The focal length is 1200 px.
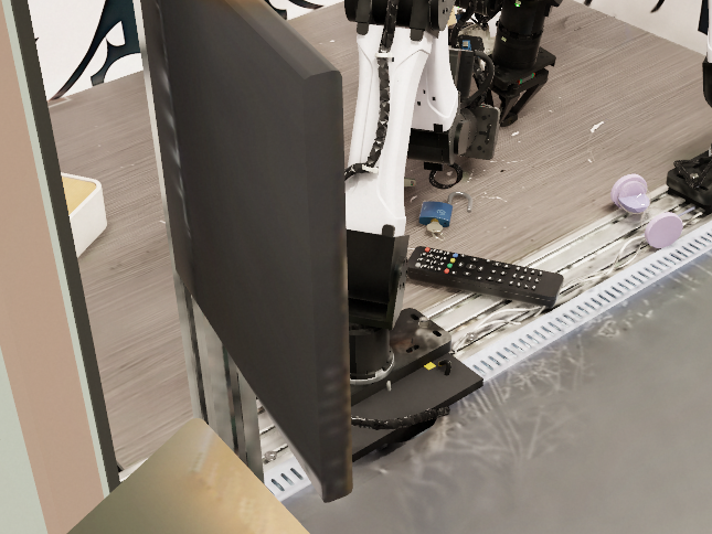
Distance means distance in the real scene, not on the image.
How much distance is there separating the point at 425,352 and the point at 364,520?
21.1 cm

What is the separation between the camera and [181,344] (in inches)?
50.58

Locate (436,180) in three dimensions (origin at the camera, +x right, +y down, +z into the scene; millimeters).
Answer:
(103, -111, 1538)

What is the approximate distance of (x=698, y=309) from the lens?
1.310 m

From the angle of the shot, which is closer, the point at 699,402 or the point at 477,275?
the point at 699,402

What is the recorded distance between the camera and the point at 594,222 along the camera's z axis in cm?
145.3

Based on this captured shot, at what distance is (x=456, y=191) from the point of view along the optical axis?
4.976ft

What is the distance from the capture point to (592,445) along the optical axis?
1146mm

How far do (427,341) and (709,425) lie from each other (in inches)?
11.36

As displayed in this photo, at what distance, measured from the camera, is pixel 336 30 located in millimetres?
1901

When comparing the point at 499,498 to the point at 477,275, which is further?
the point at 477,275

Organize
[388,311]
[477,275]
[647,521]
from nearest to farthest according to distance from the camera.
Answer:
[647,521]
[388,311]
[477,275]

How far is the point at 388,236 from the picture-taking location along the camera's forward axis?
3.691 feet

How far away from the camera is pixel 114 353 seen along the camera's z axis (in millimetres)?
1275

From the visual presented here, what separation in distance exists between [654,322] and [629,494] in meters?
0.258

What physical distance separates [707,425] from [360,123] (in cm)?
44.5

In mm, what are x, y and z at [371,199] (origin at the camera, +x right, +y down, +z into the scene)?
(15, -64, 1131)
